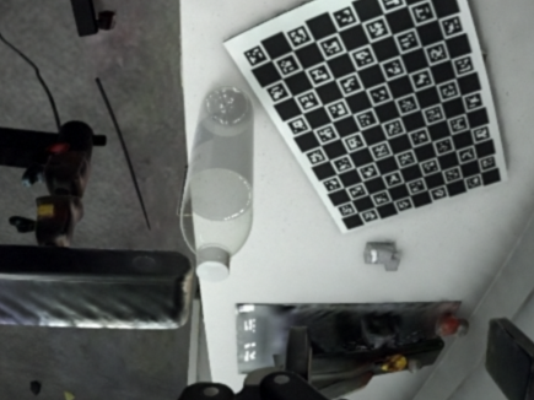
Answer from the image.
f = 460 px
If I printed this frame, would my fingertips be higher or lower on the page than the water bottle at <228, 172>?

lower

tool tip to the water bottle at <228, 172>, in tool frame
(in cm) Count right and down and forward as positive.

[-10.8, -4.4, +28.5]

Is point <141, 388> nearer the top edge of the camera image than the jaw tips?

no

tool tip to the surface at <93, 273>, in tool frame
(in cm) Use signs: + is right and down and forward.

[-14.4, -0.9, +5.3]

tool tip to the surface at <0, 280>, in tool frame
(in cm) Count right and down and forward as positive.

[-19.2, -1.0, +3.4]

